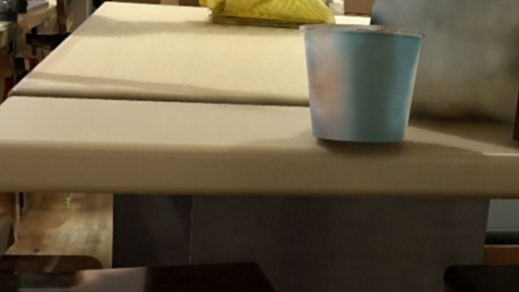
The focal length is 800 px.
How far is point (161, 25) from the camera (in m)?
1.33
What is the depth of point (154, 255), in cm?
173.0
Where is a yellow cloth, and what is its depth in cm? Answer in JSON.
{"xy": [261, 10], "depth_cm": 138.7}
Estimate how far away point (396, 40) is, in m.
0.56
